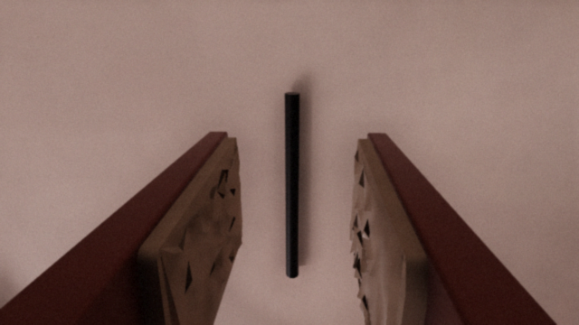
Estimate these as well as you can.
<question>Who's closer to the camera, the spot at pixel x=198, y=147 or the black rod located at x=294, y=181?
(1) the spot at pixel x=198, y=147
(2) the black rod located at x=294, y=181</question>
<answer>(1) the spot at pixel x=198, y=147</answer>
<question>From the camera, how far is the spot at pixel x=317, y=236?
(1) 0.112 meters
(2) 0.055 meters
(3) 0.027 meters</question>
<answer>(1) 0.112 meters</answer>
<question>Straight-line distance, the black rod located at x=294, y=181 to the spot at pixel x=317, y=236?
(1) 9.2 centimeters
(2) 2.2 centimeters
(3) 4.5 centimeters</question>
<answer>(2) 2.2 centimeters</answer>
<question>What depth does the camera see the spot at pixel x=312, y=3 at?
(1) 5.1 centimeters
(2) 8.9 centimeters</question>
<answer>(2) 8.9 centimeters</answer>
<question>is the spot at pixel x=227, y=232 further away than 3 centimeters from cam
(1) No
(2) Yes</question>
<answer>(2) Yes</answer>
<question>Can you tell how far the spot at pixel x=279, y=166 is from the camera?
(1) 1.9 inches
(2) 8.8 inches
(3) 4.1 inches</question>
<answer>(3) 4.1 inches</answer>
